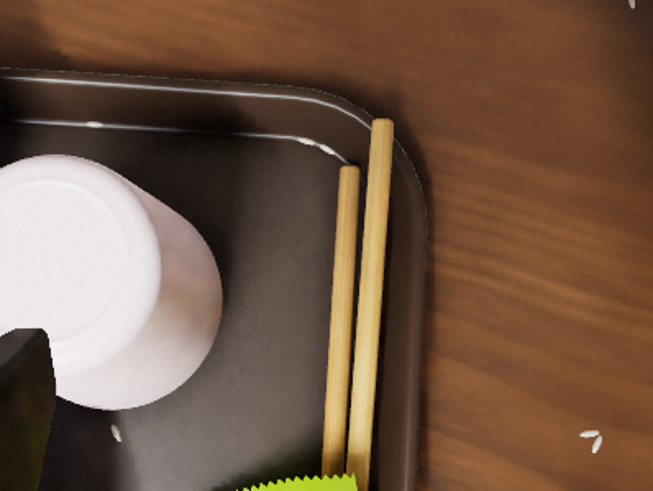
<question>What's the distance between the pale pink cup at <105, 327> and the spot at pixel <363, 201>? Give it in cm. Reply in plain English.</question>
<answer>From the pale pink cup at <105, 327> to the spot at pixel <363, 201> it is 12.3 centimeters.</answer>
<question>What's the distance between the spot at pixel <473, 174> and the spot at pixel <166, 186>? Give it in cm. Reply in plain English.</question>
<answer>From the spot at pixel <473, 174> to the spot at pixel <166, 186> it is 11.0 centimeters.</answer>
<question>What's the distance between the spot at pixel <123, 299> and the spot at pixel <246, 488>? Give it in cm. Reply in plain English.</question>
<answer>From the spot at pixel <123, 299> to the spot at pixel <246, 488> it is 10.5 centimeters.</answer>
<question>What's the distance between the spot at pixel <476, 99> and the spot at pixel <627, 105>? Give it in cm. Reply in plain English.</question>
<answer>From the spot at pixel <476, 99> to the spot at pixel <627, 105> it is 5.4 centimeters.</answer>
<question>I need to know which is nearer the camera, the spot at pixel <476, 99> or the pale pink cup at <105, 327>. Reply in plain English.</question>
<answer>Looking at the spot at pixel <476, 99> and the pale pink cup at <105, 327>, the camera sits closer to the pale pink cup at <105, 327>.</answer>
